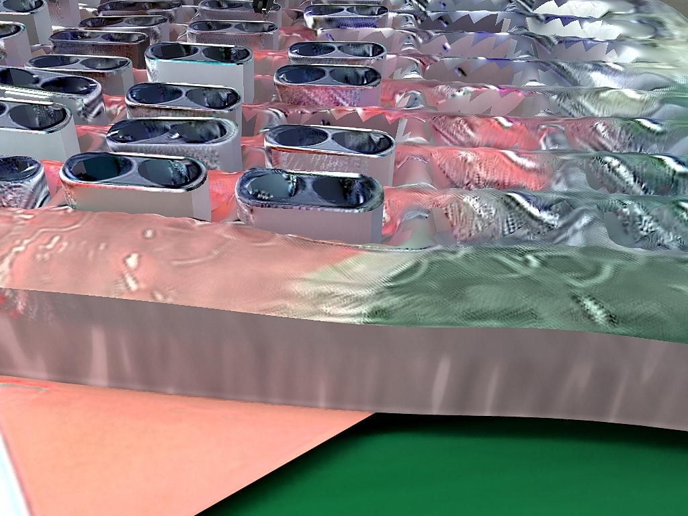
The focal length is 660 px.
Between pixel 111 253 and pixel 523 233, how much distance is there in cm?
16.1

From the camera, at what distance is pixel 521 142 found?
333mm

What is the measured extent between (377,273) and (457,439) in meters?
0.069

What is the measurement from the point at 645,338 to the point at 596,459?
0.053 metres

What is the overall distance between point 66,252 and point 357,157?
0.119 meters

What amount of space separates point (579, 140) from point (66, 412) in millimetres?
261

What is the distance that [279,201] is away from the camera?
24.6 cm

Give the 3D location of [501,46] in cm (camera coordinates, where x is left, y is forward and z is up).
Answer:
(-9.9, 41.7, 13.2)

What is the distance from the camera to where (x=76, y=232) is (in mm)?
244

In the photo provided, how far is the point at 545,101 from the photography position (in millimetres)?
351

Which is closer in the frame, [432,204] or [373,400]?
[373,400]

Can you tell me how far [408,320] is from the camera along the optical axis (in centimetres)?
22.2

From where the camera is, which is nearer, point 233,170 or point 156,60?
point 233,170

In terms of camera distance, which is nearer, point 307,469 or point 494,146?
point 307,469

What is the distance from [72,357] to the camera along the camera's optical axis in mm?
240

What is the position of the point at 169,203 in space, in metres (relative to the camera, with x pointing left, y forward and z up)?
(0.065, 0.250, 0.021)

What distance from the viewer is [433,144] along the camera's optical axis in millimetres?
310

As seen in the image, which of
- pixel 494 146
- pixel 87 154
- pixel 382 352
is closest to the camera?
pixel 382 352

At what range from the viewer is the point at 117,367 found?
23.9 cm

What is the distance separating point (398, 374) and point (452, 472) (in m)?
0.040

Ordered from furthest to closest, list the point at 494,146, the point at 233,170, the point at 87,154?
the point at 494,146 > the point at 233,170 > the point at 87,154

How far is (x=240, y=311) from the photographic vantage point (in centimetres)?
22.3

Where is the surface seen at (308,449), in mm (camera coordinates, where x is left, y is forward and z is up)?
(12, 226, -65)
